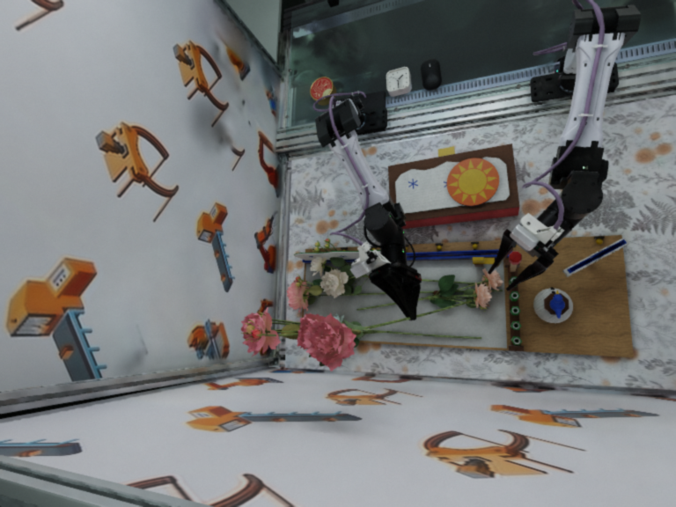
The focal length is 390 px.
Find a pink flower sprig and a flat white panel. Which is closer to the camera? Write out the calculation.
Pink flower sprig: pixel (326, 338), depth ≈ 55.9 cm
Flat white panel: pixel (428, 185), depth ≈ 106.3 cm
Depths: 55.9 < 106.3
Closer: pink flower sprig
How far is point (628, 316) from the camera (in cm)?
90.6
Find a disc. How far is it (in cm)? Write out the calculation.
Location: (472, 176)
Edge pixels: (447, 182), (499, 182)
Span in pixels = 499 - 447 = 52 px
Real span ≈ 12.8 cm
Depth = focal length * real span / span in pixels = 390 * 12.8 / 52 = 96.0 cm
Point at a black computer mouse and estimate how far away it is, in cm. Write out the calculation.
Location: (434, 82)
Edge pixels: (428, 59), (433, 89)
Span in pixels = sqrt((433 - 428)^2 + (89 - 59)^2) = 30 px
Real span ≈ 9.5 cm
Depth = focal length * real span / span in pixels = 390 * 9.5 / 30 = 123.5 cm
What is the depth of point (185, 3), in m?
1.010
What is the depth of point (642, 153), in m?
0.964
